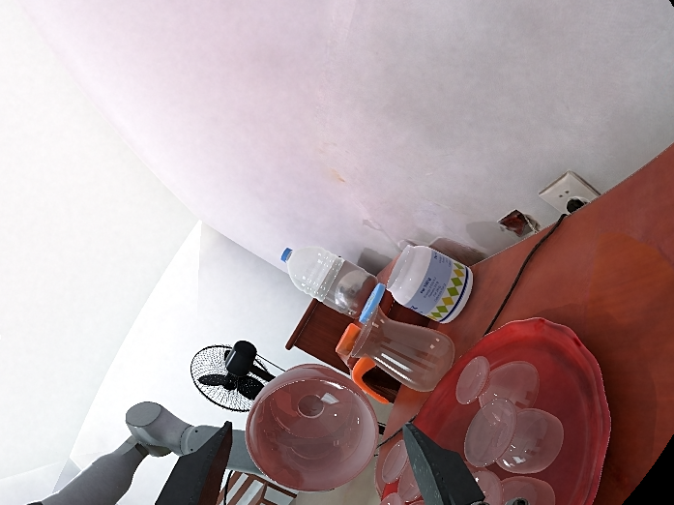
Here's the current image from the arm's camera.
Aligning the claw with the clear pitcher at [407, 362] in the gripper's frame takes 16.7 cm right and 16.1 cm down.
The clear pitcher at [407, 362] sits 40.1 cm from the gripper's fingertips.
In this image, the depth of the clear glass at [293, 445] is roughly 13.8 cm.
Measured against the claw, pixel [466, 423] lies right.
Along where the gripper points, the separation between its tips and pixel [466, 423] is 17.1 cm.
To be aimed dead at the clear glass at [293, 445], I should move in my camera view down.
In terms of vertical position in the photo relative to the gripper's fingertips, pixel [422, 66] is further up.
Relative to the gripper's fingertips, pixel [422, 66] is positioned 14.9 cm right, 30.2 cm up and 23.1 cm forward.
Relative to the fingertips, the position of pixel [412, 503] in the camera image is lower.
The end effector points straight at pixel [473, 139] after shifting 25.2 cm right and 21.7 cm up.
